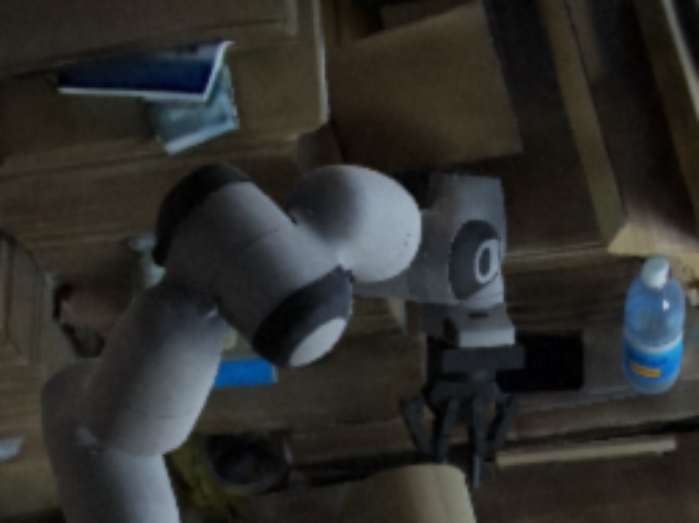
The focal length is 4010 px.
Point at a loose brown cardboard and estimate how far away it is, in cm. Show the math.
Location: (394, 89)
Edge pixels: (395, 27), (435, 167)
Span in pixels = √((435 - 395)² + (167 - 27)²) = 146 px
Actual span ≈ 16.5 cm
Depth = focal length × actual span / span in pixels = 4010 × 16.5 / 146 = 453.2 cm
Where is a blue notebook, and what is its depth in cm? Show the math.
Location: (191, 78)
Edge pixels: (58, 92), (217, 69)
Span in pixels = √((217 - 58)² + (92 - 69)²) = 161 px
Actual span ≈ 17.2 cm
Depth = focal length × actual span / span in pixels = 4010 × 17.2 / 161 = 428.4 cm
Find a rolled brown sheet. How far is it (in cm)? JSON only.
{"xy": [631, 108], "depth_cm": 433.8}
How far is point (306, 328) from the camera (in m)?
3.789
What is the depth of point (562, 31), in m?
4.280
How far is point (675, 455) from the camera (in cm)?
447.5
